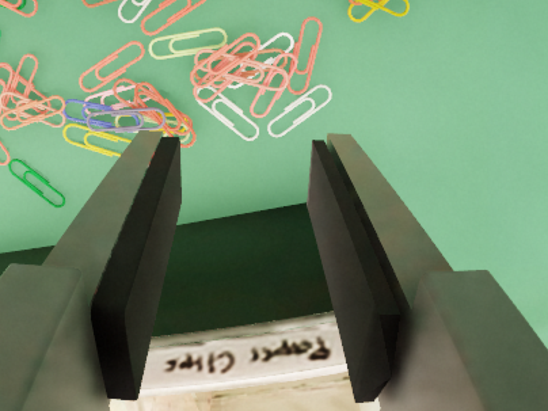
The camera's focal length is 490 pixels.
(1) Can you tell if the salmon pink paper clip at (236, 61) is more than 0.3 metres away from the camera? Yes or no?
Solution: No
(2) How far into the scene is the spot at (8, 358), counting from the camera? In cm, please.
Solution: 2.7 centimetres.
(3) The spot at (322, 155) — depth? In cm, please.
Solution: That's 7.4 centimetres.
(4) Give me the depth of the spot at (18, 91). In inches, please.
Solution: Approximately 6.4 inches.
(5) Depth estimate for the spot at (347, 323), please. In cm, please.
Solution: It's 5.2 centimetres away.
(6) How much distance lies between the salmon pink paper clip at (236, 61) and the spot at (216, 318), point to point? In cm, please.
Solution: roughly 8.3 centimetres
